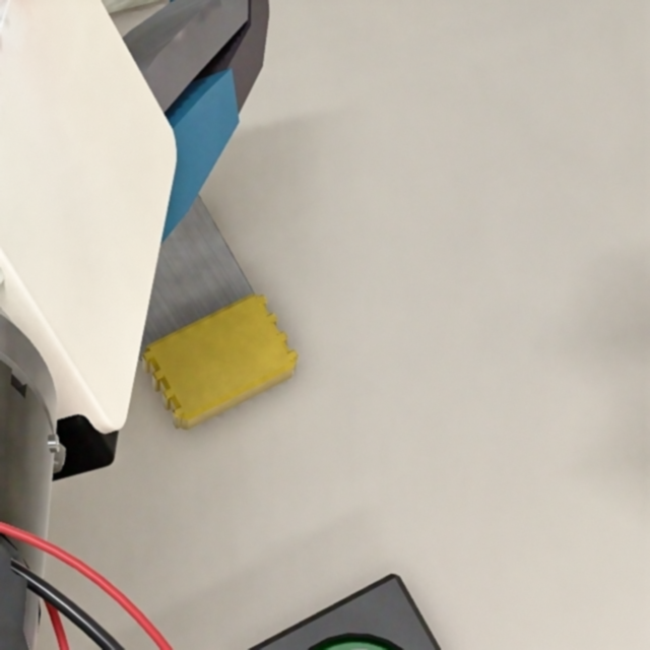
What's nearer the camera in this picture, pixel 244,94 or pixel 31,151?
pixel 31,151
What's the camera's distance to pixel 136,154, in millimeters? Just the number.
508
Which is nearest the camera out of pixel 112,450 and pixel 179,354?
pixel 112,450
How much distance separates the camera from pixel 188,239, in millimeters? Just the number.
782
